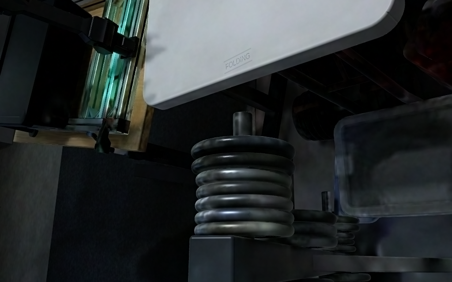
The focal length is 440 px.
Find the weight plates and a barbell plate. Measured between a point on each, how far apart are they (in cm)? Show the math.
Weight plates: pixel (242, 214), depth ≈ 48.2 cm
Barbell plate: pixel (329, 230), depth ≈ 69.7 cm
Difference across the image ≈ 15.8 cm
Depth difference = 69.7 − 48.2 = 21.5 cm
Distance = √(difference across the image² + depth difference²) = √(15.8² + 21.5²) = 26.7 cm
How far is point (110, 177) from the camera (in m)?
2.643
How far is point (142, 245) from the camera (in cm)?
229.5
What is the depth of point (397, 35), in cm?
138.4
